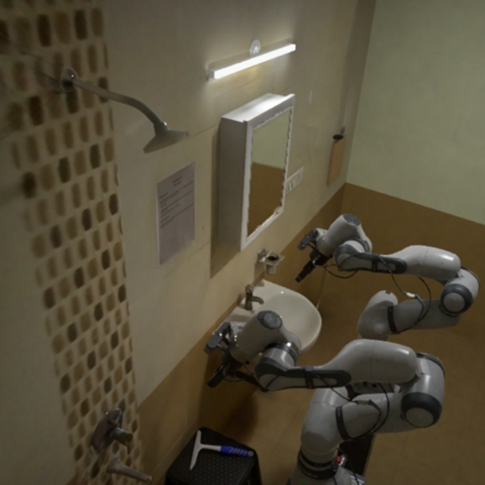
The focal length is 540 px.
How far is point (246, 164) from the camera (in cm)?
187.2
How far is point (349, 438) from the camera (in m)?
1.539
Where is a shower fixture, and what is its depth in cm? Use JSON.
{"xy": [166, 136], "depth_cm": 110.9}
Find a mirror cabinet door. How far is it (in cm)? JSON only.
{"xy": [264, 202], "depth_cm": 212.9}
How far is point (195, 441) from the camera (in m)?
2.294
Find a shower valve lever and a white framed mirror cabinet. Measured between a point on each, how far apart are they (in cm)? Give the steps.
Shower valve lever: pixel (127, 435), depth ≈ 177.2 cm
White framed mirror cabinet: pixel (229, 220), depth ≈ 203.4 cm
Offset in the image plane ≈ 79.9 cm
Depth offset = 203.4 - 177.2 = 26.2 cm
Total distance = sqrt(offset in the image plane^2 + depth offset^2) = sqrt(79.9^2 + 26.2^2) = 84.1 cm
